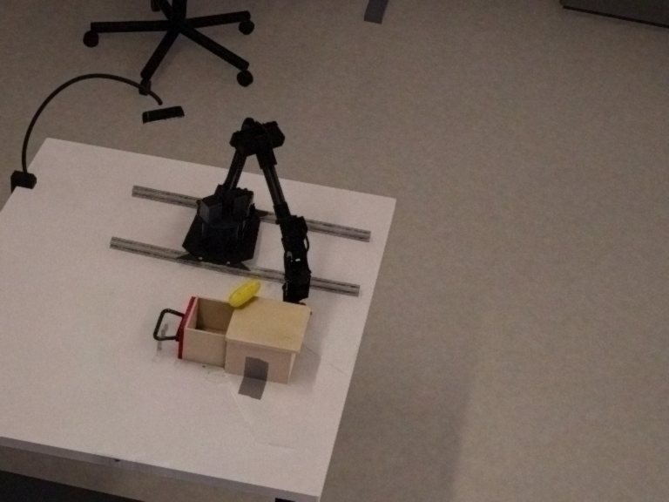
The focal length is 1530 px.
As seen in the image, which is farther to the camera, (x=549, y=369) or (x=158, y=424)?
(x=549, y=369)

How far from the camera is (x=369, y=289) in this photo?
3.49 metres

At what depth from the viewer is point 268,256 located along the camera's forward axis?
3.54 m

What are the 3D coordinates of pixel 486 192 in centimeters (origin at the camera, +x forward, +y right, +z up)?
(511.2, 50.8, 19.6)

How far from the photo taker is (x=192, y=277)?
345.1 cm

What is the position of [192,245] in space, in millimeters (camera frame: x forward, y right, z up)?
(3502, -324, 13)

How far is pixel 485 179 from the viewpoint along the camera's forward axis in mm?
5172

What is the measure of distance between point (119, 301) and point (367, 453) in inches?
39.98

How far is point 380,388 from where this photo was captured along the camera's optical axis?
14.092 ft

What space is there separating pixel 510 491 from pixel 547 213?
50.87 inches

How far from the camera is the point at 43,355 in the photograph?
3195 mm

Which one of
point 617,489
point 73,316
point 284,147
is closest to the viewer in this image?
point 73,316

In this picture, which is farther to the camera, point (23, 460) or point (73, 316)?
point (23, 460)

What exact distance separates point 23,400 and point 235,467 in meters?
0.46

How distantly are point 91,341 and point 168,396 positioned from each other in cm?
22.9

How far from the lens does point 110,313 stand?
10.902 ft

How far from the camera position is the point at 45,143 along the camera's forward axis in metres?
3.80
